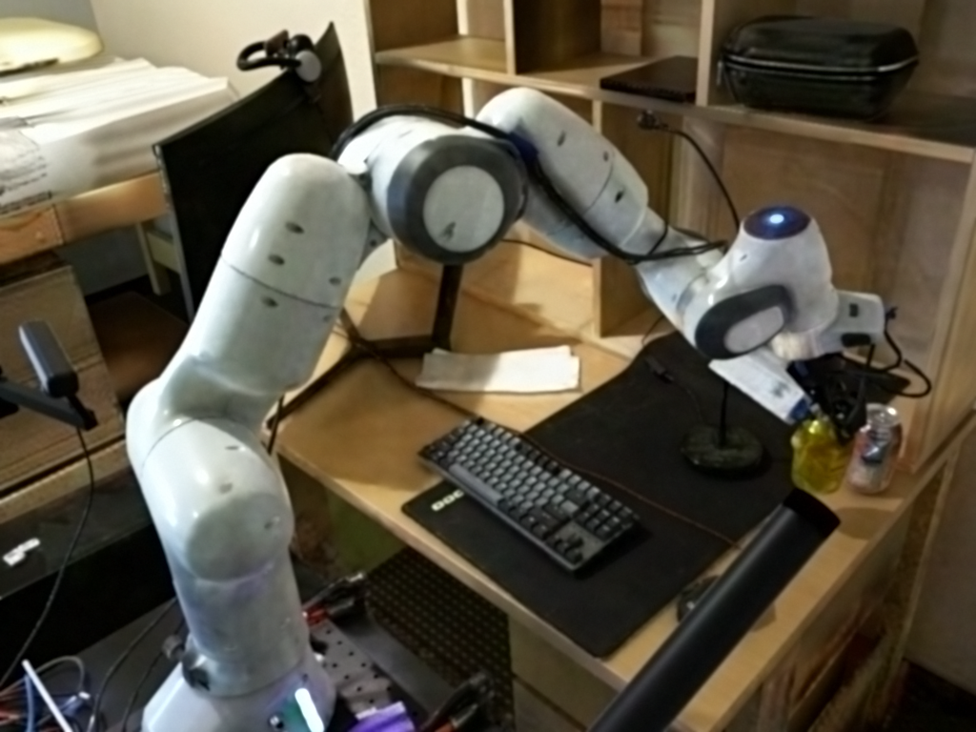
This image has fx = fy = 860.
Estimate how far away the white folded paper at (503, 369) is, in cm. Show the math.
Actual size: about 29.1 cm
Edges: (422, 371), (578, 368)
Apparent size = sqrt((578 - 422)^2 + (371 - 368)^2) = 156 px
Distance from the camera = focal length * actual size / apparent size = 860 * 29.1 / 156 = 160.4 cm
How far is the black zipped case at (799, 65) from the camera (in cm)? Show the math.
Actual size: about 25.5 cm
Edges: (719, 58), (911, 76)
Apparent size = sqrt((911 - 719)^2 + (76 - 58)^2) = 193 px
Distance from the camera = focal length * actual size / apparent size = 860 * 25.5 / 193 = 113.6 cm
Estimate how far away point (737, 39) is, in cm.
121.8
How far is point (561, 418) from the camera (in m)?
1.452
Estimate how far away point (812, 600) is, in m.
1.085
